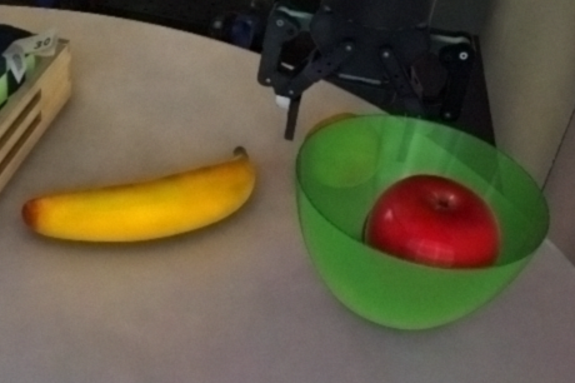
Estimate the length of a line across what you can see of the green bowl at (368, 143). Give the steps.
True size ≈ 14.8 cm
Edge pixels: (300, 221), (549, 221)
Size in the image = 549 − 300 = 249 px
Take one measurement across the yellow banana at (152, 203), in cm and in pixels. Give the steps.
True size ≈ 15.8 cm
Edge pixels: (39, 232), (254, 178)
Size in the image = √((254 − 39)² + (232 − 178)²) = 222 px
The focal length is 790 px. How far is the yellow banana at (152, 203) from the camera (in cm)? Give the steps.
Distance from the camera = focal length × true size / size in the image = 790 × 15.8 / 222 = 56.2 cm
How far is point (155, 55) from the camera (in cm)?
77.8
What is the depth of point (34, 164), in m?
0.617
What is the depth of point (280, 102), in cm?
59.5
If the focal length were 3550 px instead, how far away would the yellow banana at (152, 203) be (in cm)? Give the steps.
Distance from the camera = focal length × true size / size in the image = 3550 × 15.8 / 222 = 252.7 cm
